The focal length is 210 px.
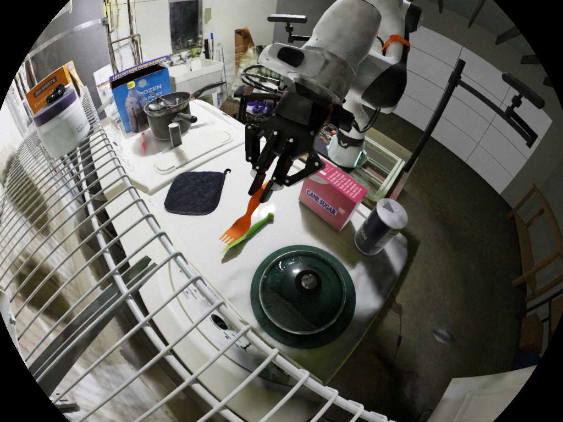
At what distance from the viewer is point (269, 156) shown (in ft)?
0.941

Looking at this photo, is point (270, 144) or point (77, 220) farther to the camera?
point (77, 220)

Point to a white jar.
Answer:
[60,136]

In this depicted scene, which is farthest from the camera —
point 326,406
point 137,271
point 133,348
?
point 133,348

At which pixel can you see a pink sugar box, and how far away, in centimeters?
(335,206), 49.5 centimeters

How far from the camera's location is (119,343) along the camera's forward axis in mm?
89

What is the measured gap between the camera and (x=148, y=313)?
81.6 cm

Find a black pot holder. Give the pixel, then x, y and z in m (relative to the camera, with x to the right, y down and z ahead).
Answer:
[198, 201], at (-0.228, -0.025, 0.532)

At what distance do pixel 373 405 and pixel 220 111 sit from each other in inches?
81.17

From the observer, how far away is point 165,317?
0.229m

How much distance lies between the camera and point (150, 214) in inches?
6.18

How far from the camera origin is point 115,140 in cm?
56.9

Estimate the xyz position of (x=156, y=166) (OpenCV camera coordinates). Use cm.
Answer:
(-43.9, -15.7, 61.9)

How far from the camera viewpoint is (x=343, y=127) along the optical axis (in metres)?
0.318

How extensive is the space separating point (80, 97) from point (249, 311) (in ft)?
2.349

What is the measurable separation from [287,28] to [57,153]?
3.089ft

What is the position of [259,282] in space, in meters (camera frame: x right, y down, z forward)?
(-0.048, 0.153, 0.424)

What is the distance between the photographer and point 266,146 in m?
0.275

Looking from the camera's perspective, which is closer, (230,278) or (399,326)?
(230,278)

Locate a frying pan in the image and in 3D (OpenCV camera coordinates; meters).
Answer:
(186,95), at (-0.407, -0.493, 0.717)

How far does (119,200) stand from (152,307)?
1.173ft

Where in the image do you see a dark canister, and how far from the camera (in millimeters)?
(386, 221), 399 millimeters

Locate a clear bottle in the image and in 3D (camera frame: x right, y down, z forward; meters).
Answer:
(135, 100), at (-0.622, -0.470, 0.634)
